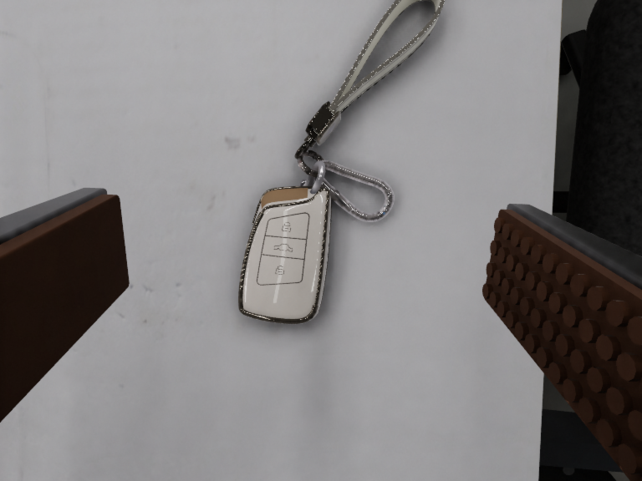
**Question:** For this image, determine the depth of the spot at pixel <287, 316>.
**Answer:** 21.3 cm.

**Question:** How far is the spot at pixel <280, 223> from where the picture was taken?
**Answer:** 20.9 cm.

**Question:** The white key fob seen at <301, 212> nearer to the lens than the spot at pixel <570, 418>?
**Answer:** Yes.

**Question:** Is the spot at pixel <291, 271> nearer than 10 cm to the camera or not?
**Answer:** No.

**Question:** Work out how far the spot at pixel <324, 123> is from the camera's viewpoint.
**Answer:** 20.4 cm.

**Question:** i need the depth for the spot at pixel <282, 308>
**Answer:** 21.2 cm.

